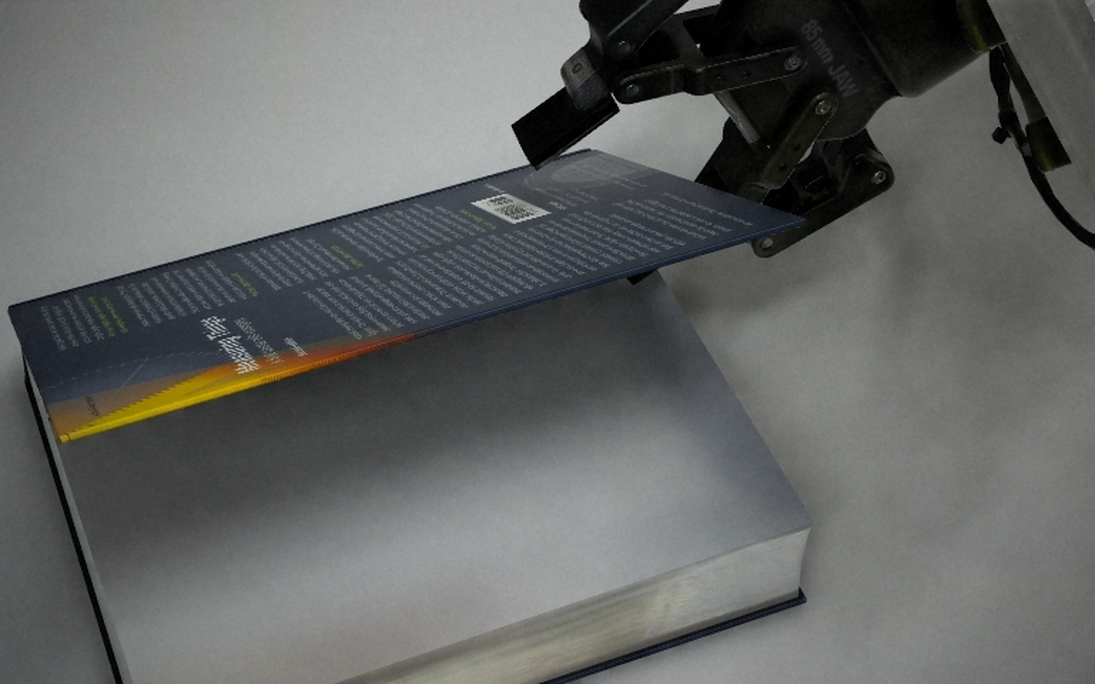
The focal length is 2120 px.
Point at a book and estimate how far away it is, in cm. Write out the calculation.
Location: (605, 520)
Edges: (75, 552), (722, 375)
Size in pixels = √((722 - 75)² + (552 - 375)²) = 671 px
True size ≈ 23.6 cm
Distance = focal length × true size / size in pixels = 2120 × 23.6 / 671 = 74.6 cm
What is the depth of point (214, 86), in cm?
94.3
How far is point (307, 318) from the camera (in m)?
0.671
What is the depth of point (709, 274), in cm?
86.2
